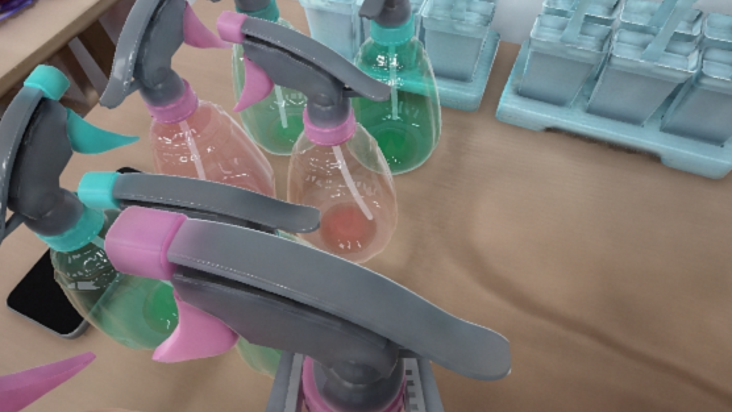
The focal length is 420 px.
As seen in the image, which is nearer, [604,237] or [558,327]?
[558,327]

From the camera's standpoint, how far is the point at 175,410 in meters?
0.297

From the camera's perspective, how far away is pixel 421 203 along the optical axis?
379 millimetres

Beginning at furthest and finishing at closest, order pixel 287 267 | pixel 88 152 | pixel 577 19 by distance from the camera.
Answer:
pixel 577 19 → pixel 88 152 → pixel 287 267

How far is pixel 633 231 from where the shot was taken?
1.167 feet

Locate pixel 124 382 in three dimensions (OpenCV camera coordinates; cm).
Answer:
(-17.9, 13.1, 30.8)

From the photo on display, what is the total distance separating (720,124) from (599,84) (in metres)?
0.097

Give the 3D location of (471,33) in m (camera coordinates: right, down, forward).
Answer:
(0.092, -0.150, 0.373)

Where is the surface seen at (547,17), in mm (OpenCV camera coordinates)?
(154, -161, 367)

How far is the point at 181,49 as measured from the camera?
1.672 ft

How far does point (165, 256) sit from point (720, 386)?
14.42 inches

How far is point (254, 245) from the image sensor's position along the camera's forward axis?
0.088 metres

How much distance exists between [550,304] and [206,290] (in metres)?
0.300

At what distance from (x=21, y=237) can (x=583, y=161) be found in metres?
0.520

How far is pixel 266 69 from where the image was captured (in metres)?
0.224

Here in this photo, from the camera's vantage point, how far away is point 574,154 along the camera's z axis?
0.399 m

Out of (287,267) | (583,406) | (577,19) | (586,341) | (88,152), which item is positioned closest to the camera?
(287,267)

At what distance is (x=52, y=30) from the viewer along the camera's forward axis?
0.514 m

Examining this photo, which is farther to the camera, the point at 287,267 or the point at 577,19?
the point at 577,19

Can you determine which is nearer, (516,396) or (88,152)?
(88,152)

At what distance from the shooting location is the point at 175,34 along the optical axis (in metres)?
0.250

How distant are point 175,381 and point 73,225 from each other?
5.99 inches

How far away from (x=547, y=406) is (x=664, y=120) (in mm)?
267
